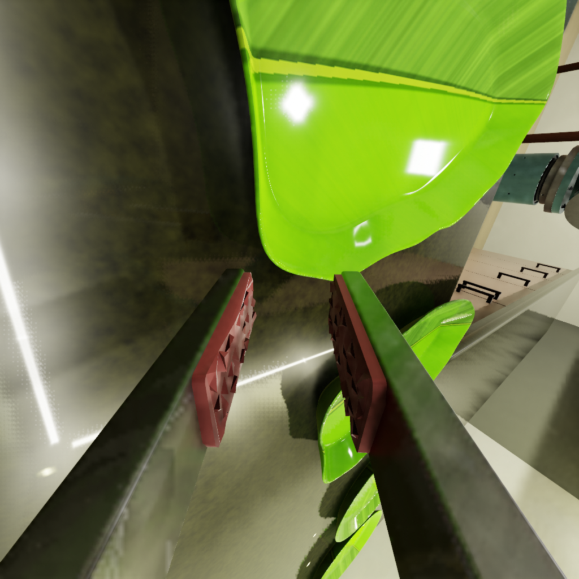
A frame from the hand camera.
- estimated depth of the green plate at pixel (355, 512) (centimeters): 42
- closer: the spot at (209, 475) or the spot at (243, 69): spot at (243, 69)
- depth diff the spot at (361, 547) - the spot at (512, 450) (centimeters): -41
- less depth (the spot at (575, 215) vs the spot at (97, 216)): spot at (97, 216)
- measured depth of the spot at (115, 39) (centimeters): 6
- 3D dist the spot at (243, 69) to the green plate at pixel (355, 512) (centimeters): 58
